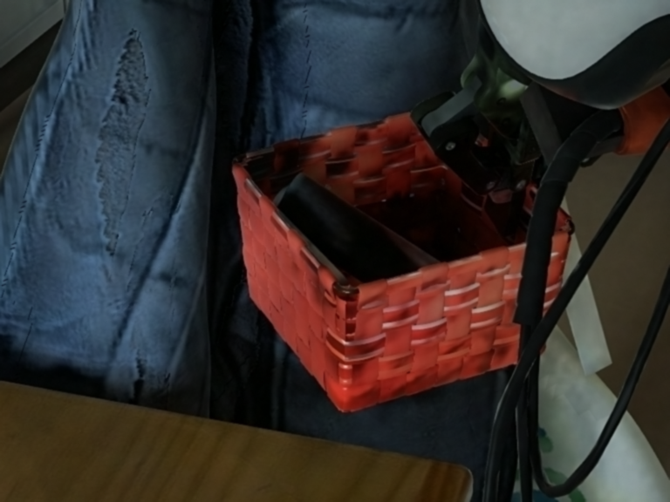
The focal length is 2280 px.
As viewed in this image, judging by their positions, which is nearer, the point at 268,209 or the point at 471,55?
the point at 268,209

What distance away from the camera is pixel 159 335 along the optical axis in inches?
49.07

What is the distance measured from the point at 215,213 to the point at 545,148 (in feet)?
1.242

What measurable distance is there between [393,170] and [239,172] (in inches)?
3.87

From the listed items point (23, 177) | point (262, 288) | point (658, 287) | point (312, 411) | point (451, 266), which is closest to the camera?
point (451, 266)

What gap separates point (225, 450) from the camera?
3.890 ft

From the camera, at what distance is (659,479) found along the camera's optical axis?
1518 millimetres

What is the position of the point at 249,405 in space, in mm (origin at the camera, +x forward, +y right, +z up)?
(1332, -50, -90)

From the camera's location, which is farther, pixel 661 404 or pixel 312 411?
pixel 661 404

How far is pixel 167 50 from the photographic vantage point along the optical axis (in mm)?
1197

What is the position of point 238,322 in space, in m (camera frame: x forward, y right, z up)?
(1.330, -0.056, -0.041)

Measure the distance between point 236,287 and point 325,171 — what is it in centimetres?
17.5

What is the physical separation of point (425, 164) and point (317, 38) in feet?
0.328

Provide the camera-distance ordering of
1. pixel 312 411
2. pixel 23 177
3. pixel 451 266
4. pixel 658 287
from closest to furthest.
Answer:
pixel 451 266 < pixel 23 177 < pixel 312 411 < pixel 658 287

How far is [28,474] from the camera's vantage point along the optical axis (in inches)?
46.12

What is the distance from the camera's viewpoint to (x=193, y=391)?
4.167ft

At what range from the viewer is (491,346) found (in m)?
1.114

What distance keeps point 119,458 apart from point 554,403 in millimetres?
428

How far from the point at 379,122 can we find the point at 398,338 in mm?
141

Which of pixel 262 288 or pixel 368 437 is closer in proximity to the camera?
pixel 262 288

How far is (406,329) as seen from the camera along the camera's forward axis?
1077 mm

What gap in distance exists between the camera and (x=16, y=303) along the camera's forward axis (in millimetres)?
1261

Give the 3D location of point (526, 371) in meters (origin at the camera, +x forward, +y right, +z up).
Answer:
(0.796, 0.067, -0.042)
